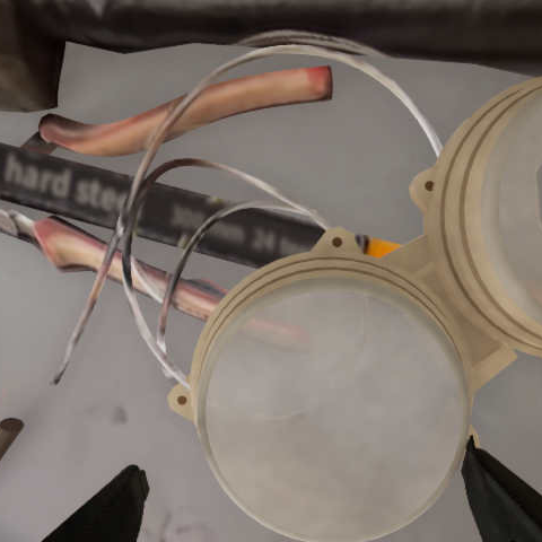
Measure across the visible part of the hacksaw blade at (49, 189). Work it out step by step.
Real span ≈ 2.2 cm
Edge pixels: (44, 210), (58, 158)
Apparent span = √((58 − 44)² + (210 − 158)²) = 54 px
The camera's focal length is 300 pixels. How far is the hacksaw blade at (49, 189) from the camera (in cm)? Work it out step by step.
Depth = focal length × real span ÷ apparent span = 300 × 2.2 ÷ 54 = 12.2 cm
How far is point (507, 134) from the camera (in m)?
0.086
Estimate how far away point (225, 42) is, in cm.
11.7
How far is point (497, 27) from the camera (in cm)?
9.9
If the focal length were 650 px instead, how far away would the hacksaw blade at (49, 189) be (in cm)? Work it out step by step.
Depth = focal length × real span ÷ apparent span = 650 × 2.2 ÷ 54 = 26.5 cm
